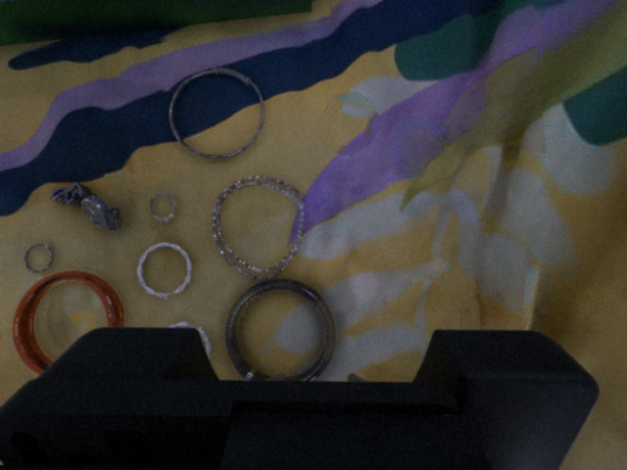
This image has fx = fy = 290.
To grab the silver wristwatch, do I steer left or right?
Answer: left
Identify whether the silver hoop earring @ (161, 245) is left or right of the gripper in the image.
Answer: left
How far does the arm still need to advance before the fingertips are even with the silver hoop earring @ (161, 245) (cm)? Just the number.
Answer: 7.9
What is the depth gap between the gripper fingertips and the silver wristwatch, along the approach direction only (cm)? Just the number.
Answer: 7.5
Would the gripper have to move left or right to meet the silver beaded jewellery?
Answer: left
Left or right: which way must the jaws travel to line up with the reddish-brown bangle @ (35, 354)?
Answer: left
How much more must the gripper move forward for its fingers to be level with the silver beaded jewellery (cm)? Just the number.
Answer: 7.6
